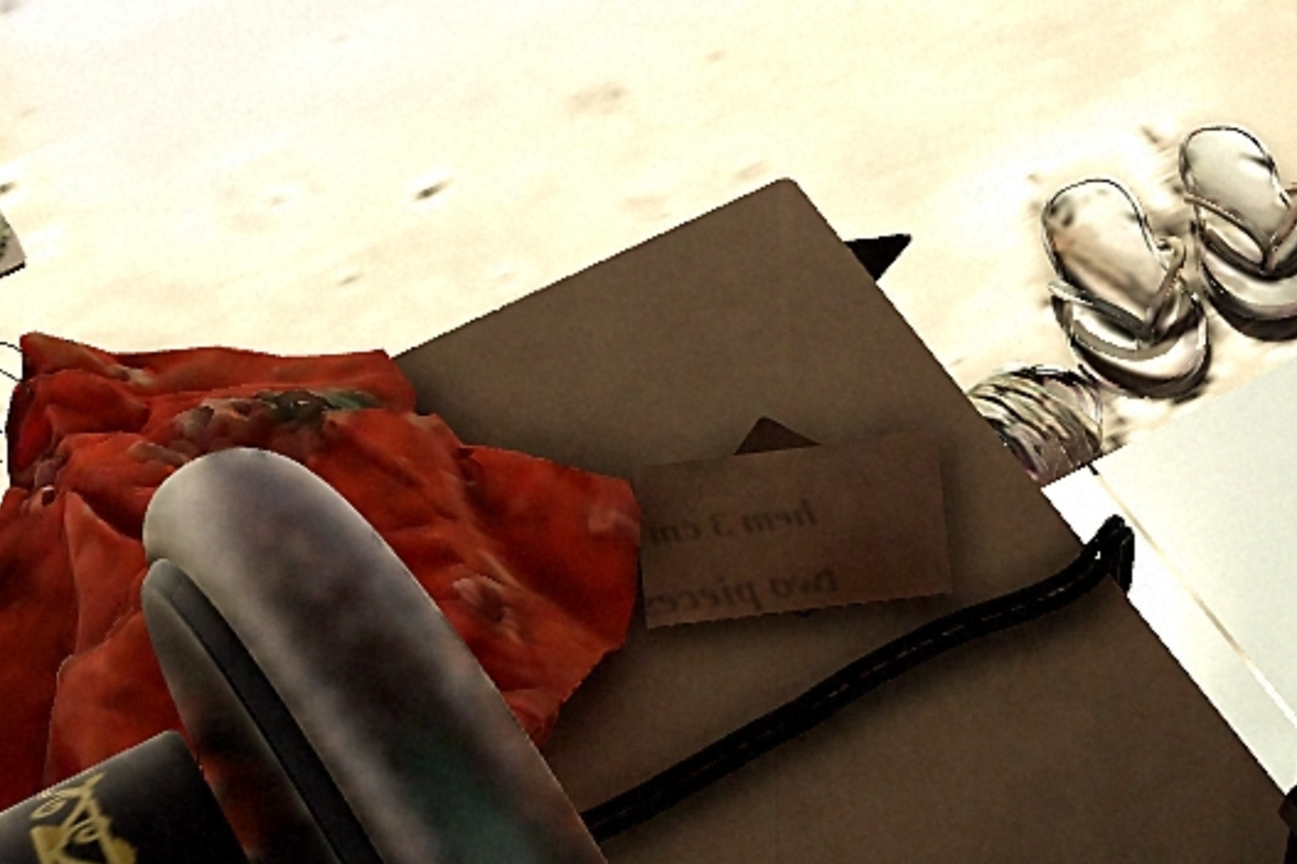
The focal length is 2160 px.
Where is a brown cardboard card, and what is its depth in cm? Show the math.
Position in the image: (761, 510)
Opposite edges: (640, 545), (944, 510)
Span in pixels = √((944 - 640)² + (545 - 510)²) = 306 px
Physical span ≈ 6.0 cm
Distance = focal length × physical span / span in pixels = 2160 × 6.0 / 306 = 42.4 cm
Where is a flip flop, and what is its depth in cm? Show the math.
Position in the image: (1118, 348)
Opposite edges: (1063, 303), (1183, 266)
Span in pixels = √((1183 - 1063)² + (303 - 266)²) = 126 px
Physical span ≈ 8.7 cm
Distance = focal length × physical span / span in pixels = 2160 × 8.7 / 126 = 149.1 cm
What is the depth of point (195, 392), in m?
0.43
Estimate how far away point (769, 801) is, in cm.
40.0
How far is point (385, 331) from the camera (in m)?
1.51
